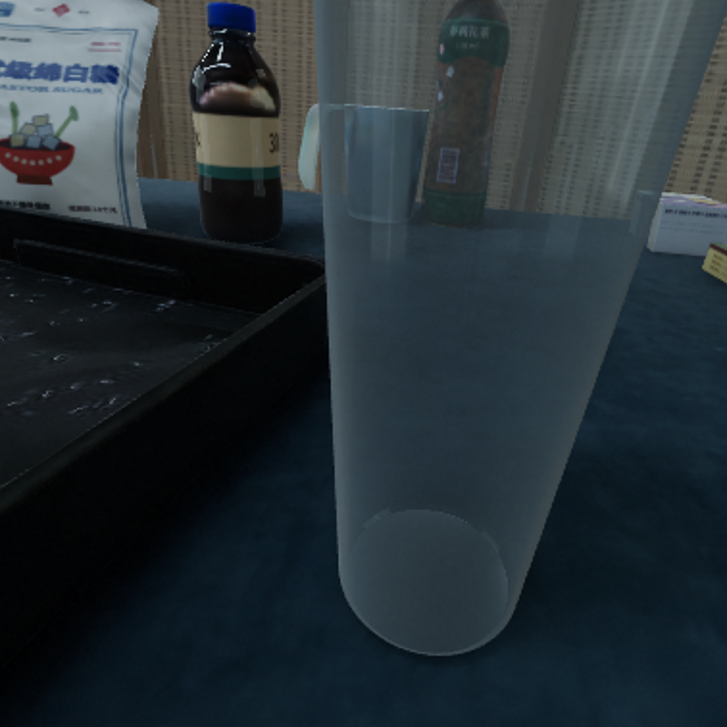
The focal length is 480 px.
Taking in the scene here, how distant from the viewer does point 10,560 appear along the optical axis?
93 mm

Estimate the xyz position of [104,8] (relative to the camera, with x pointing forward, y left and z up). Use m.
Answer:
(0.343, 0.188, 0.261)

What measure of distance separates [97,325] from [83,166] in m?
0.180

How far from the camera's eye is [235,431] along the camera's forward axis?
0.516 ft

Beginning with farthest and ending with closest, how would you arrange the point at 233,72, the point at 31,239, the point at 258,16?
the point at 258,16, the point at 233,72, the point at 31,239

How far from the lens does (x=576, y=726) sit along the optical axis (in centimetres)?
9.3

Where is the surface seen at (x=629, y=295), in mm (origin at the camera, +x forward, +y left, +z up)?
(303, -175, 46)

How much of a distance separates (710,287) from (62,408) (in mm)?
387

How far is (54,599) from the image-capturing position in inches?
4.18

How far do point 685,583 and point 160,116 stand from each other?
143.4 cm

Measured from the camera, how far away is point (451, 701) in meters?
0.096

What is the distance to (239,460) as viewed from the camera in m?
0.153

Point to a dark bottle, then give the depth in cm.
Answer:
[225, 100], 30.1 cm

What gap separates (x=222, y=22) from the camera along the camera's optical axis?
0.292 metres

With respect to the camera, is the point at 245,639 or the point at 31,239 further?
the point at 31,239

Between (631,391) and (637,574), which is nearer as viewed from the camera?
(637,574)

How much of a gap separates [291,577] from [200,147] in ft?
0.986

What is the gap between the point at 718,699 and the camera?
97 mm

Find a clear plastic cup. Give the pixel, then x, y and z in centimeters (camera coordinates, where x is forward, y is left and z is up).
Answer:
(502, 118), at (4.7, -1.5, 2.6)
